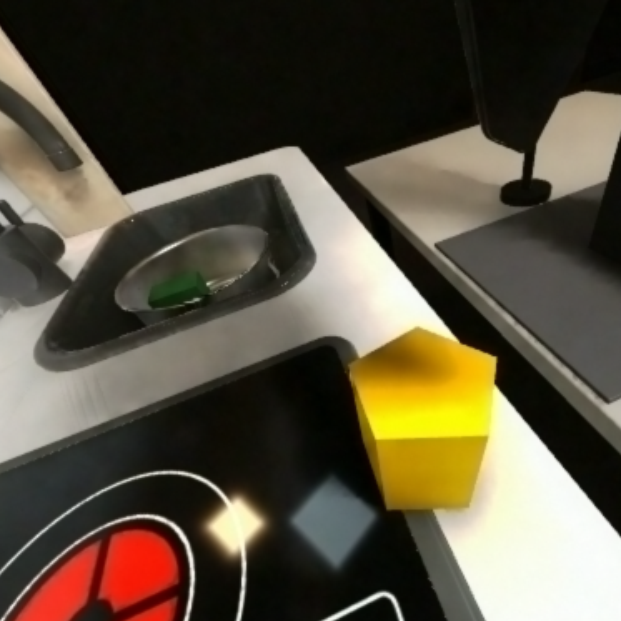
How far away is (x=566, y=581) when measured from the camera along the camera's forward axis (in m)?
0.06

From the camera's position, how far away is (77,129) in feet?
5.23

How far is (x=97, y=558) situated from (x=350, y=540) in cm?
8.2

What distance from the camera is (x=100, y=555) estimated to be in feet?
0.39

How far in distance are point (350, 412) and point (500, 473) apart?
5.6 centimetres

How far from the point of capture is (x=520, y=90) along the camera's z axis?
0.06 metres

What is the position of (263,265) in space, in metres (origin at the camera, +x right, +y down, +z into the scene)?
(-0.023, -0.032, 0.281)

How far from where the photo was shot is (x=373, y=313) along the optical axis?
0.17m

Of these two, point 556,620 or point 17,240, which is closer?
point 556,620

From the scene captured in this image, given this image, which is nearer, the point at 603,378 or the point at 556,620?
the point at 556,620

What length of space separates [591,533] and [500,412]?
4.3cm

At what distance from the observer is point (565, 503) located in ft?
0.24

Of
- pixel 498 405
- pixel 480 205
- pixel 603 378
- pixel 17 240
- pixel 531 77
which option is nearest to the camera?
pixel 531 77

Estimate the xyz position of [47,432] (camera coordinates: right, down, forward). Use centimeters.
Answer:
(-11.1, 5.9, 18.4)

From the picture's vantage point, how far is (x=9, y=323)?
0.975 feet

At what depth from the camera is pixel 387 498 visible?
85mm

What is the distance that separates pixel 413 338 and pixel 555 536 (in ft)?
0.22

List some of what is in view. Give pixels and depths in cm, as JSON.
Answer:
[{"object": "yellow block", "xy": [413, 448], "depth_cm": 6.8}]
